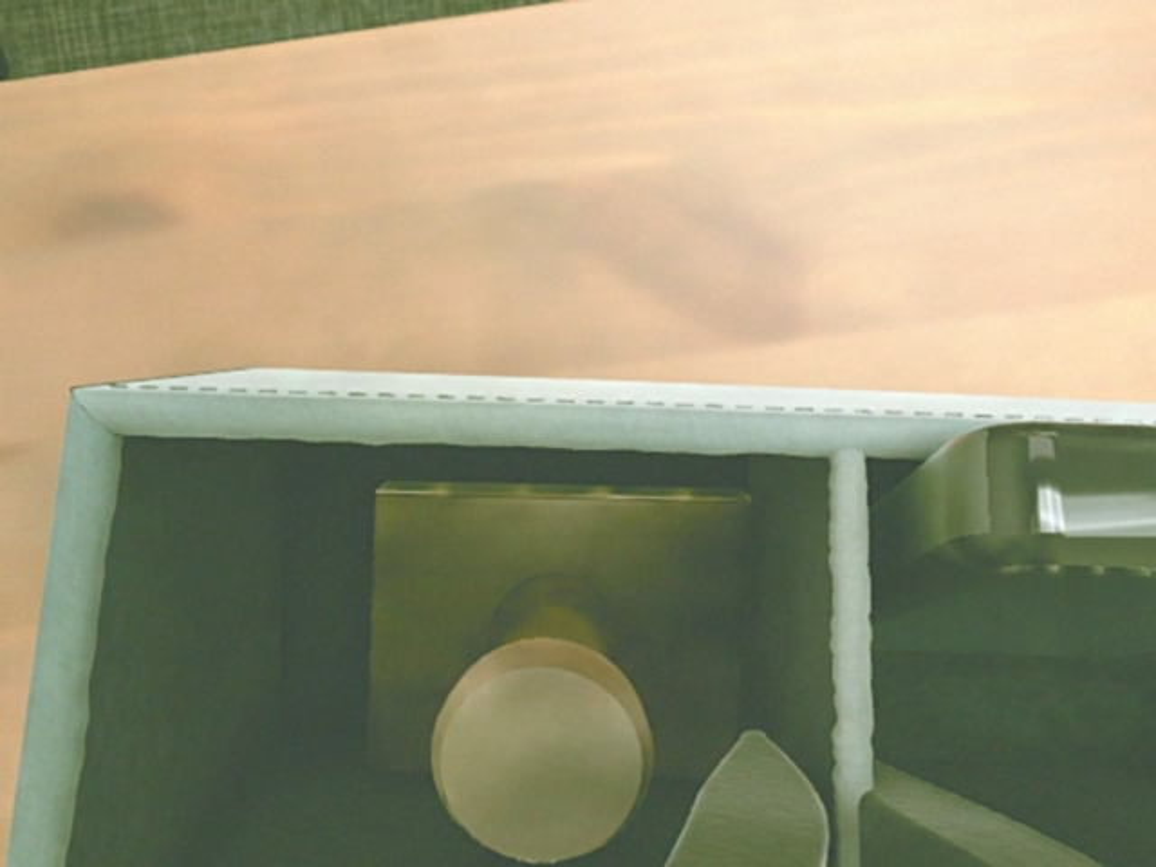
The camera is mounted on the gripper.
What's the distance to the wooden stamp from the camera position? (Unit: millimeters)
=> 148
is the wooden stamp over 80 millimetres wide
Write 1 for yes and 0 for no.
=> 0
